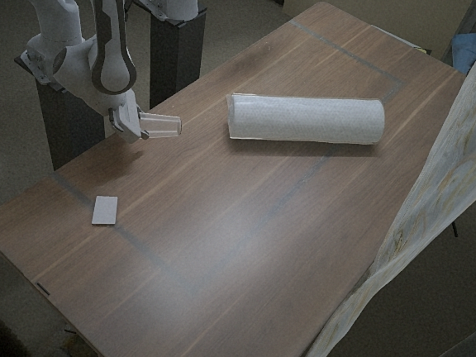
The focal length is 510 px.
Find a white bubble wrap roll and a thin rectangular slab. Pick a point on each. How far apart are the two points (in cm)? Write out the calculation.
White bubble wrap roll: pixel (371, 113), depth ≈ 139.0 cm
Thin rectangular slab: pixel (102, 211), depth ≈ 122.6 cm
Offset across the image ≈ 74.2 cm
Depth offset = 139.0 − 122.6 = 16.4 cm
Distance = √(offset across the image² + depth offset²) = √(74.2² + 16.4²) = 76.0 cm
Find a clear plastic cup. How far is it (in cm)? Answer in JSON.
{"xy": [154, 127], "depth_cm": 135.2}
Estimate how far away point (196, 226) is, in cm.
123.4
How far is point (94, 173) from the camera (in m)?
1.310
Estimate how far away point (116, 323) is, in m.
1.058
